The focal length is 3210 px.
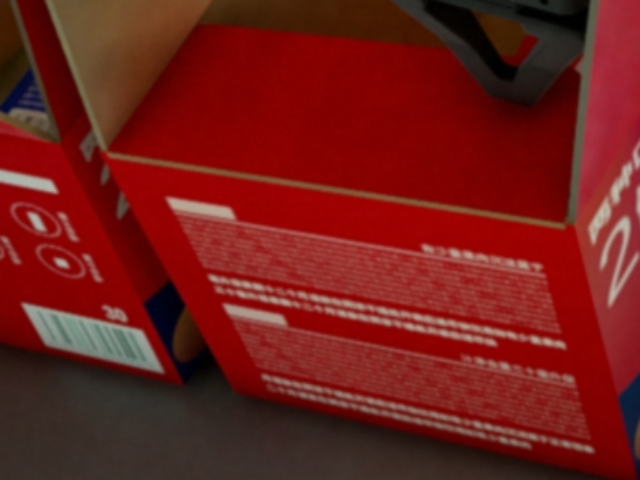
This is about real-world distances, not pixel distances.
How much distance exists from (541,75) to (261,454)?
0.201 m

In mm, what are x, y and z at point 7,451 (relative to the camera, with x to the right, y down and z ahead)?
(-105, 71, 1077)

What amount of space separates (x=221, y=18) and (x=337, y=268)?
3.56 inches

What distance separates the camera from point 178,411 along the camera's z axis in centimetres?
106.7

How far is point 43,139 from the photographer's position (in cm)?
97.1

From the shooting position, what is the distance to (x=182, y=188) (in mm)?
966

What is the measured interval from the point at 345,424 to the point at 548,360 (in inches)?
4.12

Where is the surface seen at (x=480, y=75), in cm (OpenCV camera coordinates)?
(4.6, -4.7, 92.0)

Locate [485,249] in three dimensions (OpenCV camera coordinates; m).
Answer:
(0.048, 0.003, 0.927)

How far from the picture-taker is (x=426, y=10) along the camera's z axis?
34.80 inches

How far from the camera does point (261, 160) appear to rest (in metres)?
0.946

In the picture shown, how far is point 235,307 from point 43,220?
2.62 inches

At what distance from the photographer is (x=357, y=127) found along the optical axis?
37.15 inches

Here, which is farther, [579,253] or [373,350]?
[373,350]

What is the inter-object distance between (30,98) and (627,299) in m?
0.273

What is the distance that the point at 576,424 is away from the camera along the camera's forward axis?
0.986 metres

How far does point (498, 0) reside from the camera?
2.811ft

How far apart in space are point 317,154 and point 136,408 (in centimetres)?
16.6

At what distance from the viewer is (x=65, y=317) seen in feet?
3.506
